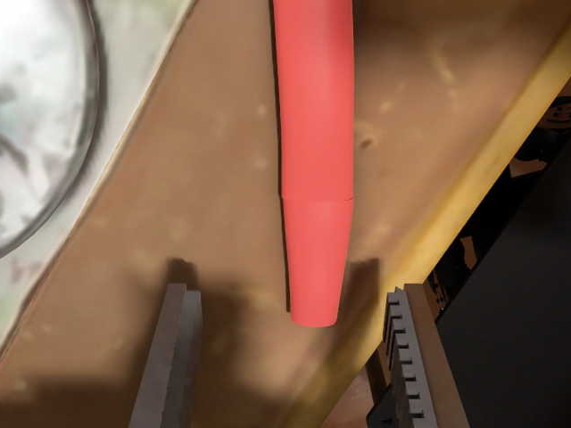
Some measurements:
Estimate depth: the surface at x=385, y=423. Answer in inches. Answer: Depth: 29.5 in.
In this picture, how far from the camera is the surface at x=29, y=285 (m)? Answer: Roughly 0.170 m.
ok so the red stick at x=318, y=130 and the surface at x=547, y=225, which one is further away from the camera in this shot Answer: The surface at x=547, y=225 is further away.
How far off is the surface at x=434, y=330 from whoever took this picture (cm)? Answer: 13.0 cm.
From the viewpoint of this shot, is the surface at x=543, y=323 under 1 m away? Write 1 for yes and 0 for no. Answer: 1
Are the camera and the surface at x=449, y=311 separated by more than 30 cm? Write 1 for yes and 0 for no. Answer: 1
